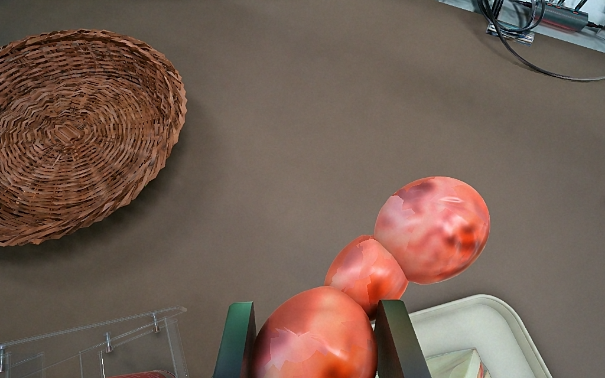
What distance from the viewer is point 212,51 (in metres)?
0.491

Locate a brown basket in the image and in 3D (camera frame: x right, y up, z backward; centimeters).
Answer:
[22,113], at (-35.3, 9.6, -38.5)

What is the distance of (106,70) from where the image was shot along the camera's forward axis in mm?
432

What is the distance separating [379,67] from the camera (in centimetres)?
49.1

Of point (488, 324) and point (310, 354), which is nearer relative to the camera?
point (310, 354)

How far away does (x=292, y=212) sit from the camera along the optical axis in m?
0.365

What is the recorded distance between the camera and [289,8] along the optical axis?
55.3cm

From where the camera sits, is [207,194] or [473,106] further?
[473,106]

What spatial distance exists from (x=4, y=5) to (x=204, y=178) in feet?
1.664

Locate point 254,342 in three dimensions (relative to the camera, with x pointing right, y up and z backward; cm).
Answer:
(-1.4, -4.4, -8.8)

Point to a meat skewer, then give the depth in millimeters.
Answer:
(424, 234), 90 millimeters

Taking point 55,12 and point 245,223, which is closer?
point 245,223

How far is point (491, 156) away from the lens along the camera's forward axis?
16.46 inches

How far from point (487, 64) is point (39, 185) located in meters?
0.657

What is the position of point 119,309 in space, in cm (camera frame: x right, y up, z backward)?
(-18.4, -12.1, -30.7)

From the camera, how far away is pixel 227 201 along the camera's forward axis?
1.207 feet

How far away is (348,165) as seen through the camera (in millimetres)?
401

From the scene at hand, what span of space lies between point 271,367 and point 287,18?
22.85 inches

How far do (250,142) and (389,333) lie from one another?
36.1 centimetres
